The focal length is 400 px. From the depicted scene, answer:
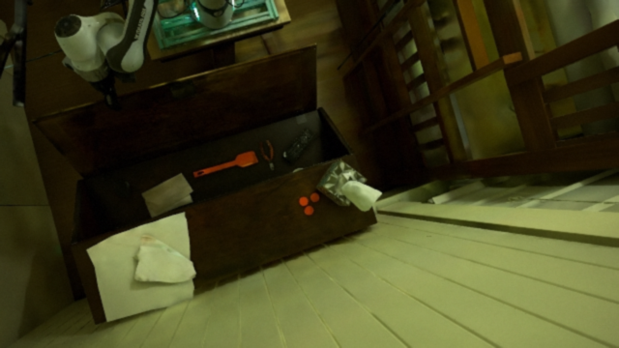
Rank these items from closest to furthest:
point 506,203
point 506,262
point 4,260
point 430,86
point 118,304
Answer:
point 506,262, point 506,203, point 118,304, point 430,86, point 4,260

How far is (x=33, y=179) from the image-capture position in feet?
7.05

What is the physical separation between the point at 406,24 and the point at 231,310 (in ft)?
4.87

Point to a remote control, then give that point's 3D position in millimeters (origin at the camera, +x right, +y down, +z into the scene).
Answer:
(294, 148), at (-63, -107, 1677)

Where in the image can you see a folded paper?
(166,197)

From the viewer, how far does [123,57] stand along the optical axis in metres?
1.05

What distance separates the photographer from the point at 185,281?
135.0 cm

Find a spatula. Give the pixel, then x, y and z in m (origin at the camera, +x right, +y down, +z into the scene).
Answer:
[242, 162], at (-0.276, -0.046, 1.651)

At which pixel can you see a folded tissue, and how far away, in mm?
[158,262], 1324 mm

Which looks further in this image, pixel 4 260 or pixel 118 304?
pixel 4 260

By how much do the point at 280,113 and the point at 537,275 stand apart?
1.19 meters

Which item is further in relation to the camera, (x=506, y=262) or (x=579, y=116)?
(x=579, y=116)

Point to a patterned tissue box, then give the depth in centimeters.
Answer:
(327,188), 131.9 centimeters

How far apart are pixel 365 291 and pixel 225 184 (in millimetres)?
935

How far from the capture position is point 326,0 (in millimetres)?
2606

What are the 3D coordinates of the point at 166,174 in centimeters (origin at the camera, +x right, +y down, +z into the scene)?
(-57.1, 0.2, 160.9)

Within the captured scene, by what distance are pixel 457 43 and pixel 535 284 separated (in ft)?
4.81

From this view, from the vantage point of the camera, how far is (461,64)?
6.018 feet

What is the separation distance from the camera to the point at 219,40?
1691 mm

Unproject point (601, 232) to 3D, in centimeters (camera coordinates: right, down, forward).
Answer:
(51.3, 10.3, 70.7)

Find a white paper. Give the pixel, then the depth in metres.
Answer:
(117, 251), 1.320 metres

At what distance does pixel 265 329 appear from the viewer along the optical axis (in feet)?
2.72

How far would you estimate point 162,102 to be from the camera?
1.40m
